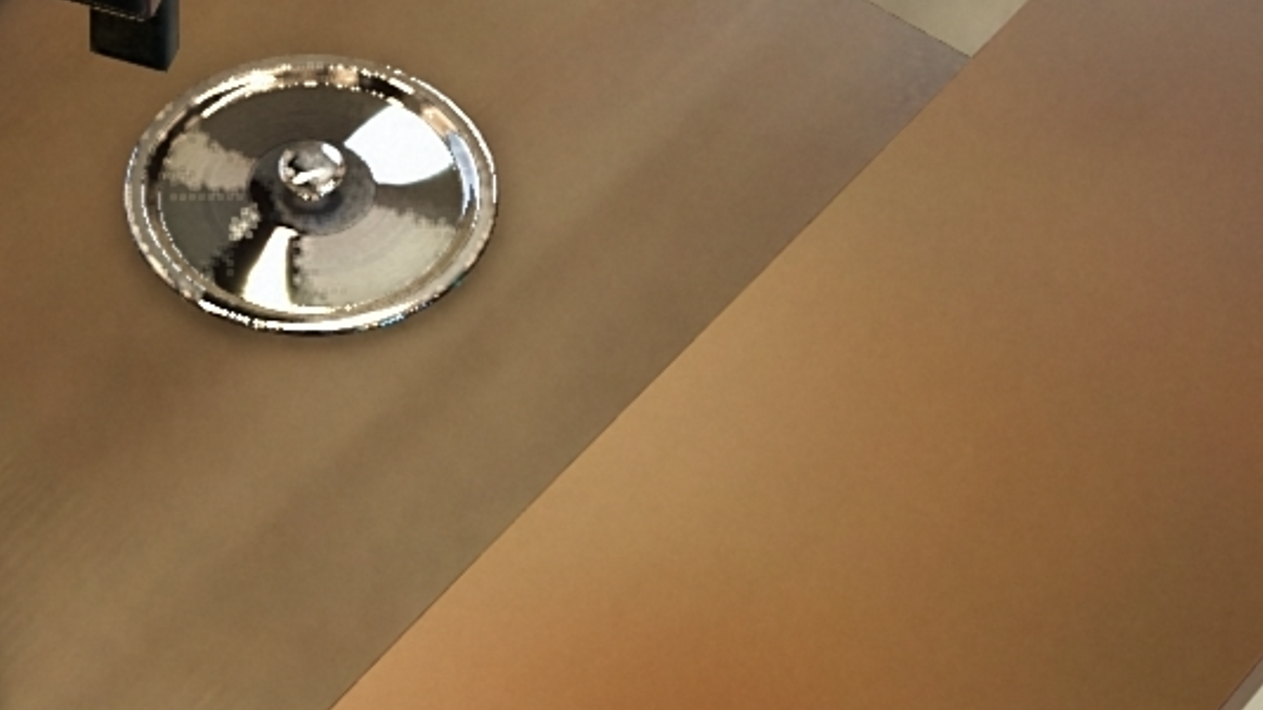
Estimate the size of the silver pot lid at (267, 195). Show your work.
Real size ≈ 9.8 cm
Opposite edges: (125, 195), (498, 195)
Size in pixels = 498 - 125 = 373 px
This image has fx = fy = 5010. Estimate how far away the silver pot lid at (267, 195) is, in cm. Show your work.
Depth = focal length × real size / size in pixels = 5010 × 9.8 / 373 = 131.6 cm
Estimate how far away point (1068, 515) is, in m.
1.100
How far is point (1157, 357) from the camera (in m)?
1.133
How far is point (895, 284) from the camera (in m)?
1.146
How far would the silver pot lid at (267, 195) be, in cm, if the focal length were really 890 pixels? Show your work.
Depth = focal length × real size / size in pixels = 890 × 9.8 / 373 = 23.4 cm
